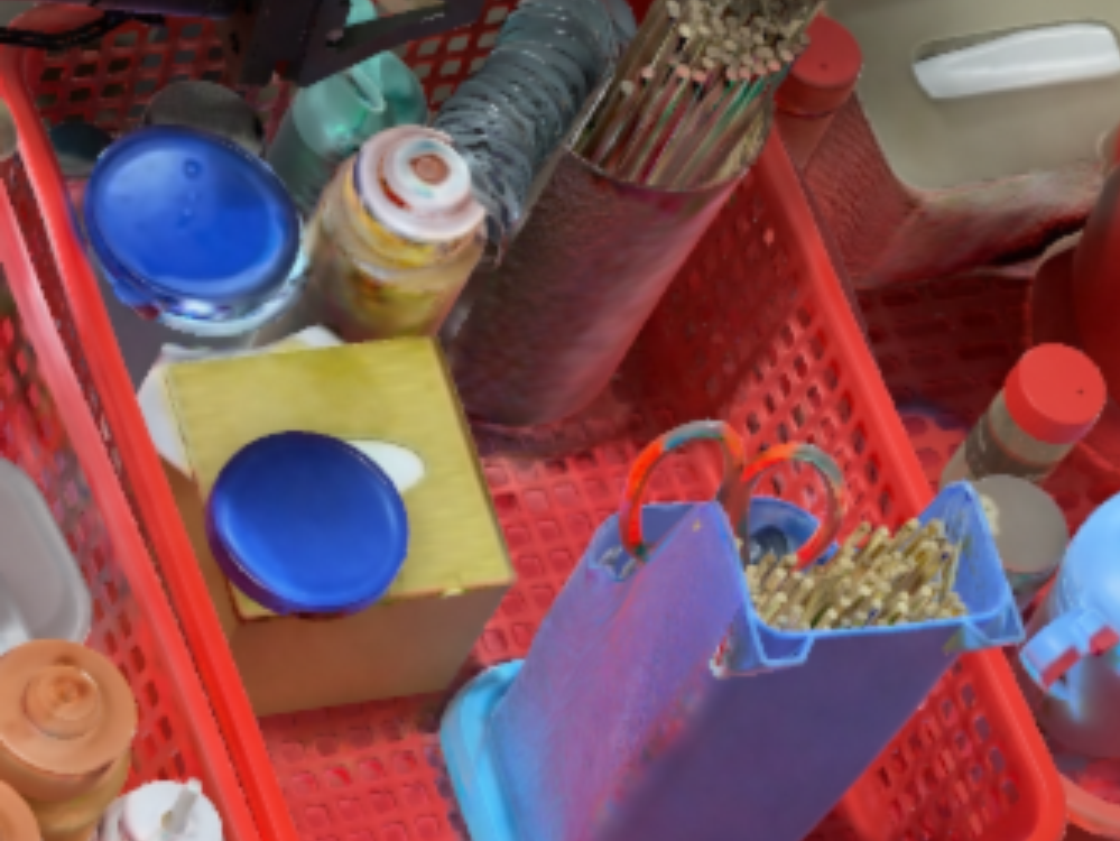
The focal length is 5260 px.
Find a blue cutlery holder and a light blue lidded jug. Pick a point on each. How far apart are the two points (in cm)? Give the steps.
Blue cutlery holder: pixel (566, 772), depth ≈ 210.4 cm
Light blue lidded jug: pixel (1118, 674), depth ≈ 224.2 cm
Offset in the image plane ≈ 22.4 cm
Depth offset = 224.2 − 210.4 = 13.8 cm
Distance = √(offset in the image plane² + depth offset²) = √(22.4² + 13.8²) = 26.3 cm
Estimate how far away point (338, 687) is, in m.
2.157
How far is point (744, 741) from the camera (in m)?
2.021
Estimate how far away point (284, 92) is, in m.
2.267
